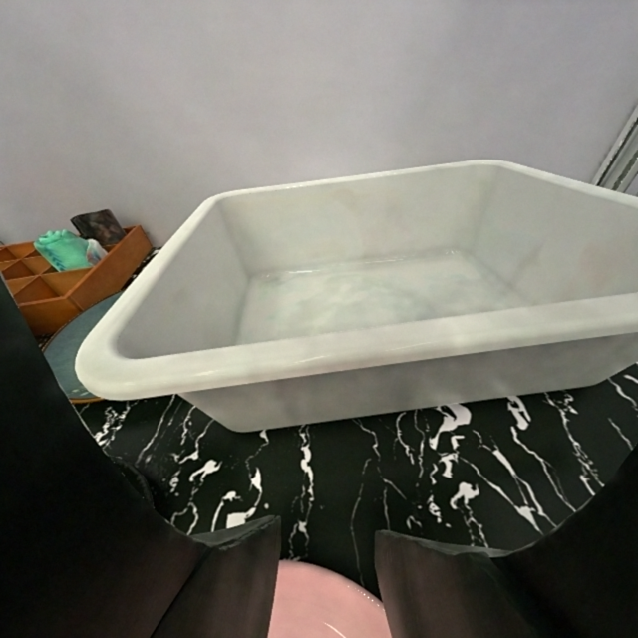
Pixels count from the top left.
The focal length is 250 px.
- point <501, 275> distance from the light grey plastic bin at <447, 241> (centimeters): 10.2
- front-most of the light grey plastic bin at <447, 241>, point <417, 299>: point <417, 299>
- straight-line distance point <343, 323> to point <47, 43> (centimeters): 56.8
